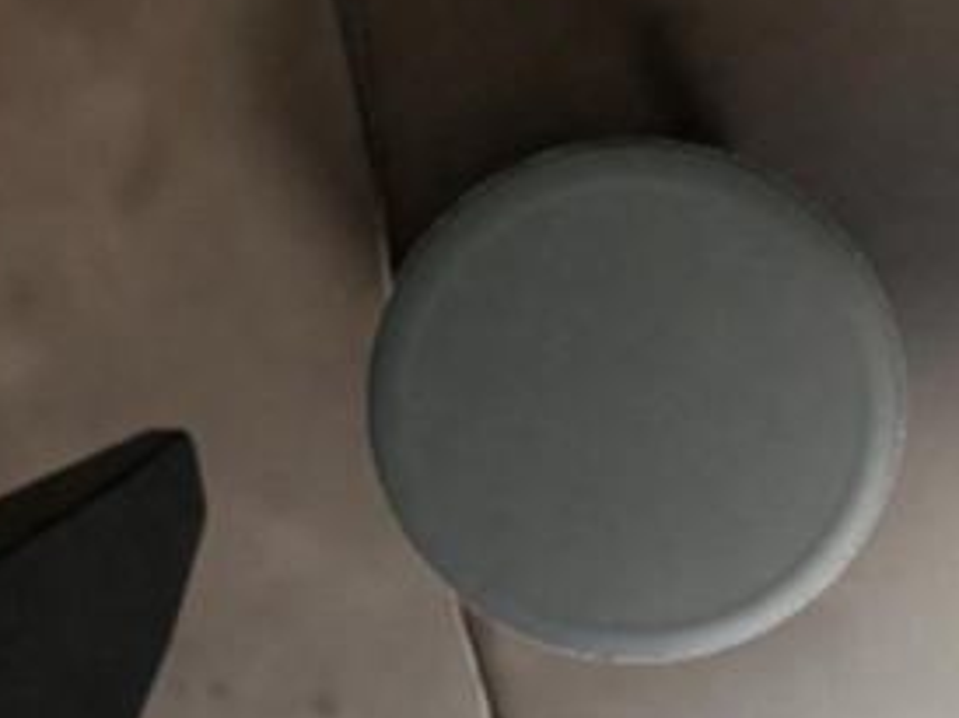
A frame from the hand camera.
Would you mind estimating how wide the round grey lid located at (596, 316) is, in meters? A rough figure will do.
0.06 meters
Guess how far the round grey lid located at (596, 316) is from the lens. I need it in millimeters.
122 millimeters
